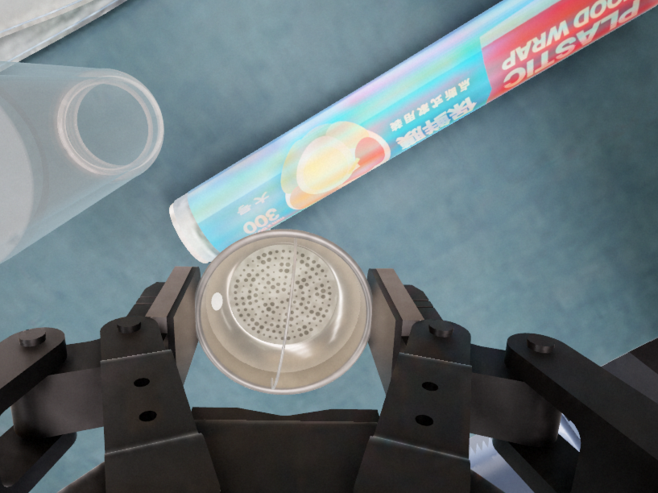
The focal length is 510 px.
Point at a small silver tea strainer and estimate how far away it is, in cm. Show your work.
Location: (276, 279)
Edge pixels: (194, 311), (371, 311)
Span in pixels = 371 − 194 = 177 px
Physical span ≈ 5.0 cm
Depth = focal length × physical span ÷ span in pixels = 510 × 5.0 ÷ 177 = 14.4 cm
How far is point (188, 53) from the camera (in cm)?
32.0
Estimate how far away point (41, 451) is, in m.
0.101
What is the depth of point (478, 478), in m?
0.070
